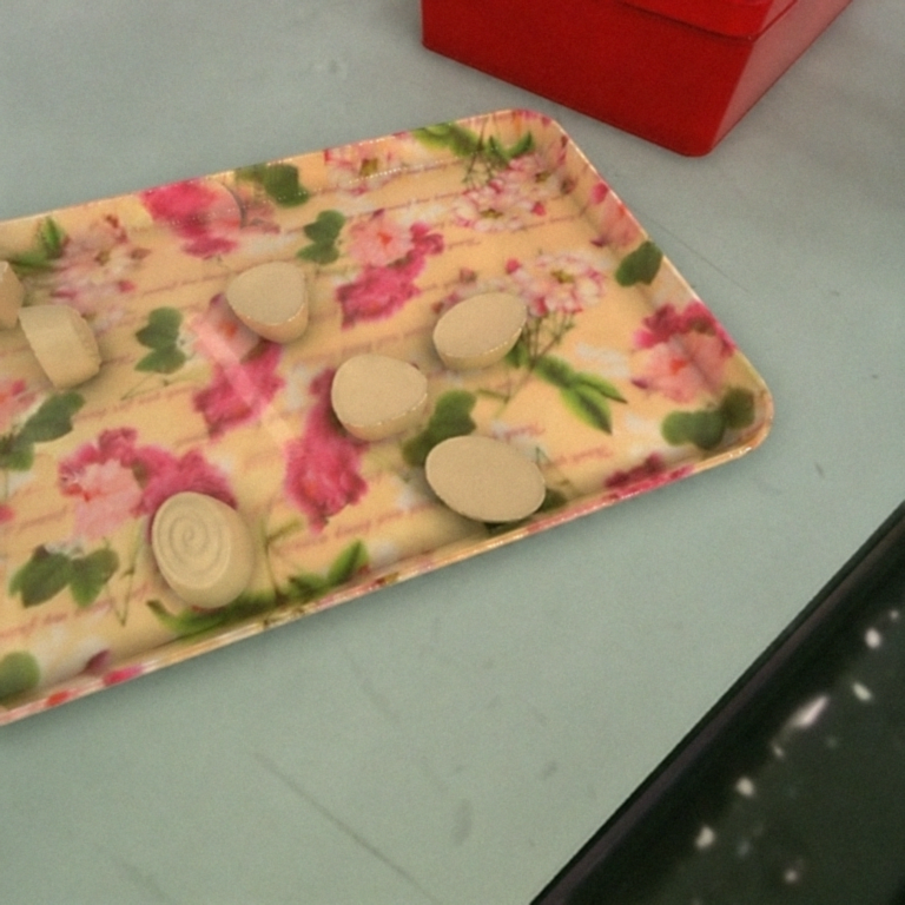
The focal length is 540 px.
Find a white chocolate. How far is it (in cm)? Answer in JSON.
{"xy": [207, 537], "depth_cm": 16.8}
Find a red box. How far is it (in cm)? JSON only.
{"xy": [675, 93], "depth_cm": 26.9}
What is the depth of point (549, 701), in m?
0.162
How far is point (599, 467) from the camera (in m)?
0.194
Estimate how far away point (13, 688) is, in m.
0.161
